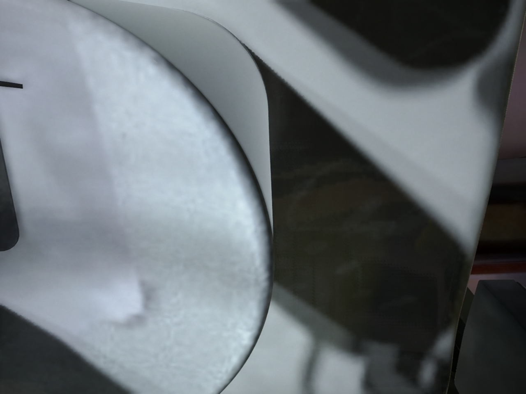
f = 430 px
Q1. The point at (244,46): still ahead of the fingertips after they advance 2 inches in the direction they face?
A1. yep

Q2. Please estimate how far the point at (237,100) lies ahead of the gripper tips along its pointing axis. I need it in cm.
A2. 1.3 centimeters

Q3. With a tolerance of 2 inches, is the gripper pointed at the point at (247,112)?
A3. yep

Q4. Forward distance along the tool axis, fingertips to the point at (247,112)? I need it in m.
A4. 0.017 meters

